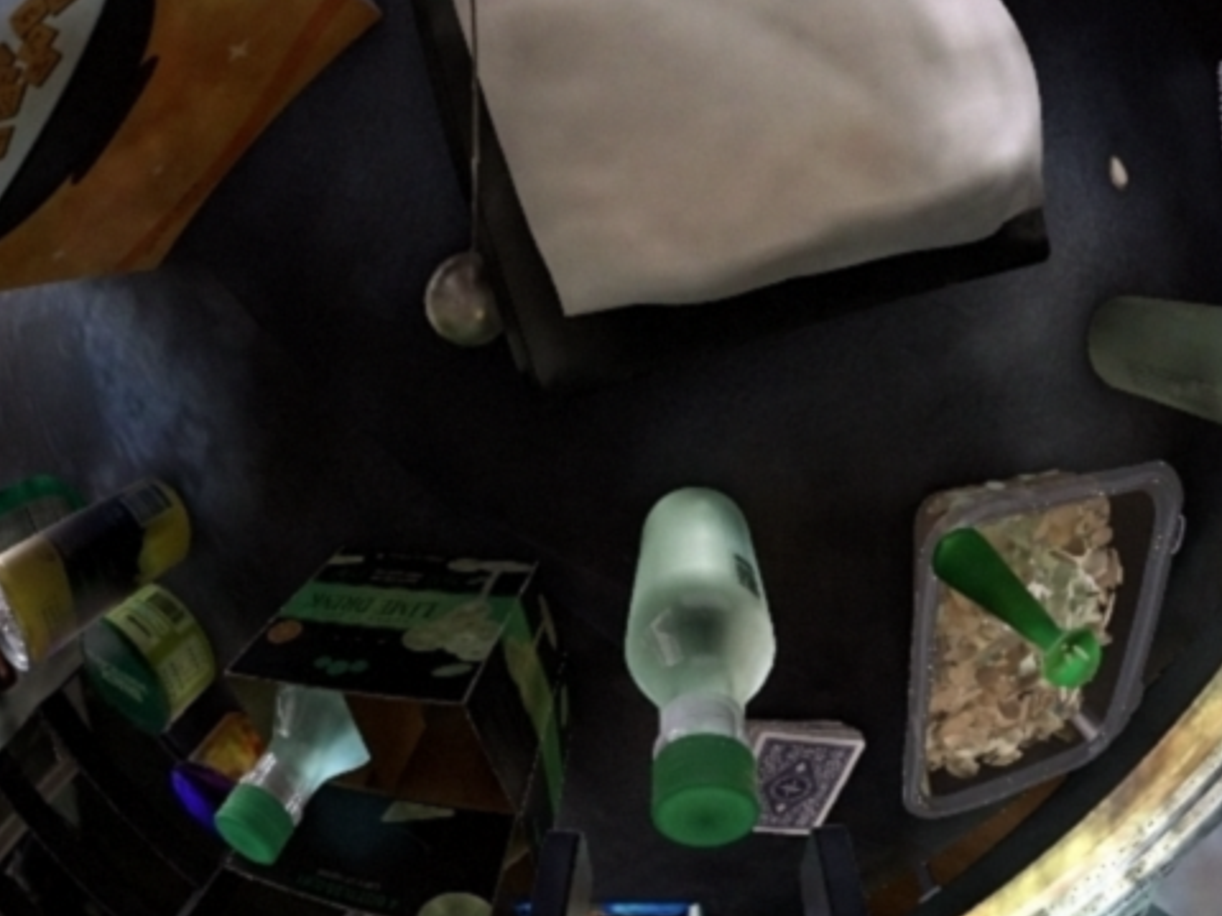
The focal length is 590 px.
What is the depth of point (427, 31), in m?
0.172
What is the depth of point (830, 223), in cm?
16.3
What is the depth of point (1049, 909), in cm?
32.7
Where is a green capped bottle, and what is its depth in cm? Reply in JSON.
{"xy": [684, 598], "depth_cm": 17.1}
